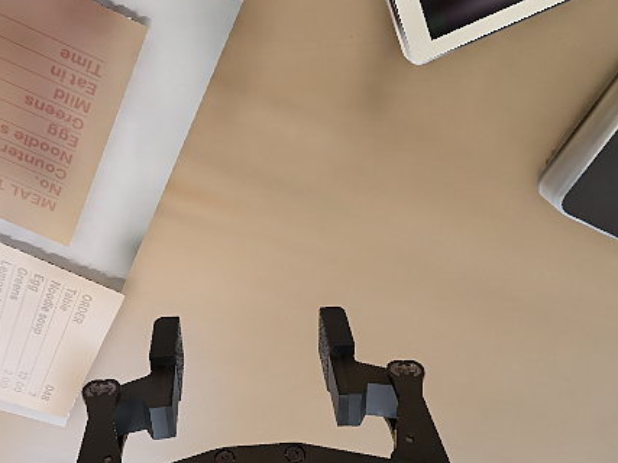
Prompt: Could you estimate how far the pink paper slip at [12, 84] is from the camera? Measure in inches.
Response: 7.1 inches

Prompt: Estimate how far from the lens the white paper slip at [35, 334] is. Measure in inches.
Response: 9.2 inches

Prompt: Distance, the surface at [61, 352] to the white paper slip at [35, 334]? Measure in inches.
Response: 0.5 inches

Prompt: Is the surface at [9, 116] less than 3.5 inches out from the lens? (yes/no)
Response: No

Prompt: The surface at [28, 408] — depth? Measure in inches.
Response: 10.1 inches

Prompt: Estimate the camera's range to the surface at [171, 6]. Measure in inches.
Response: 7.0 inches

